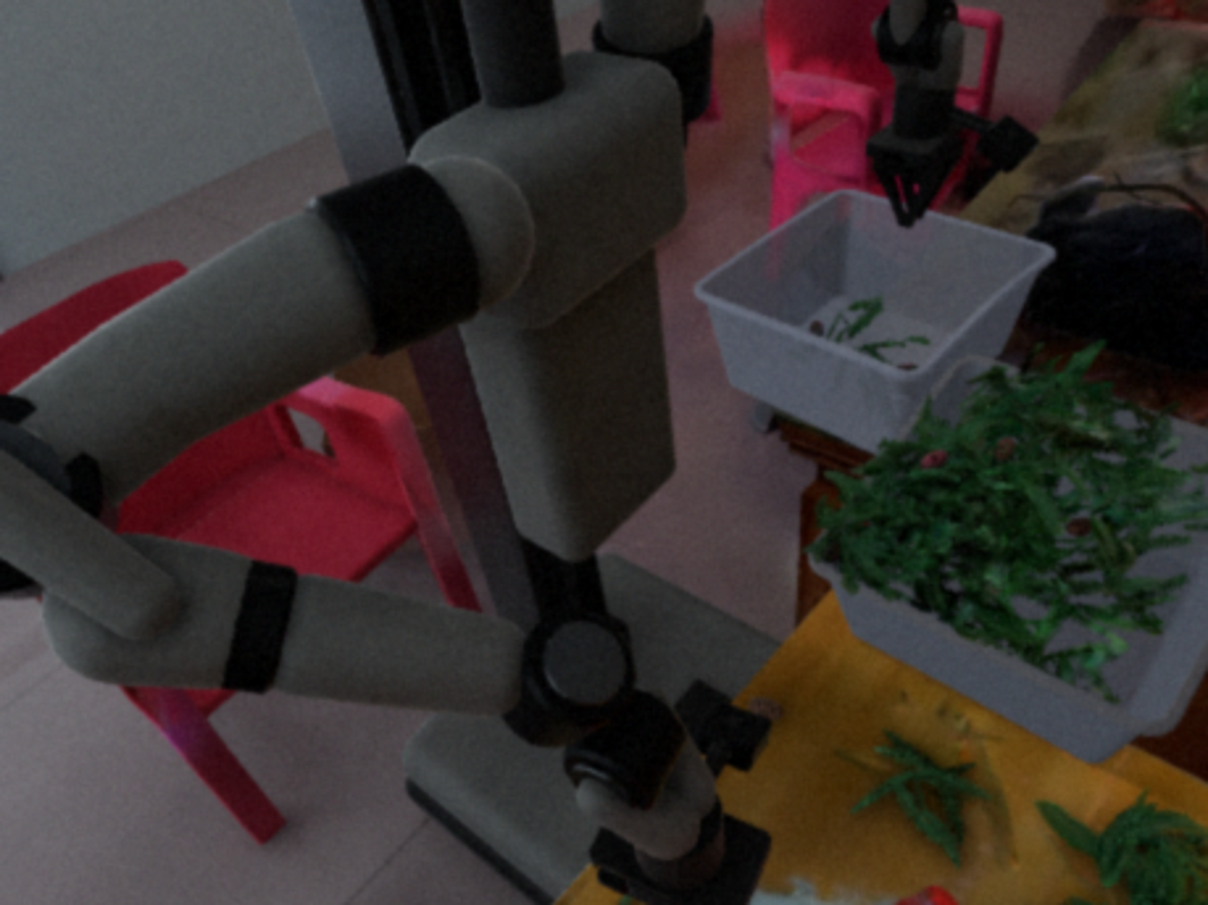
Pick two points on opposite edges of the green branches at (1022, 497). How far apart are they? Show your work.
Real size ≈ 25.3 cm
Edge pixels: (915, 424), (1170, 599)
Size in pixels = √((1170 − 915)² + (599 − 424)²) = 309 px
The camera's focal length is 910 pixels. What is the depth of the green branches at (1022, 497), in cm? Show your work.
Distance = focal length × real size / size in pixels = 910 × 25.3 / 309 = 74.5 cm
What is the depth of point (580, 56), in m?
0.67
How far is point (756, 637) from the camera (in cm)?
129.6
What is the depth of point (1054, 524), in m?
0.67
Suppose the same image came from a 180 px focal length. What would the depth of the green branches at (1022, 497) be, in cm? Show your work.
Distance = focal length × real size / size in pixels = 180 × 25.3 / 309 = 14.7 cm
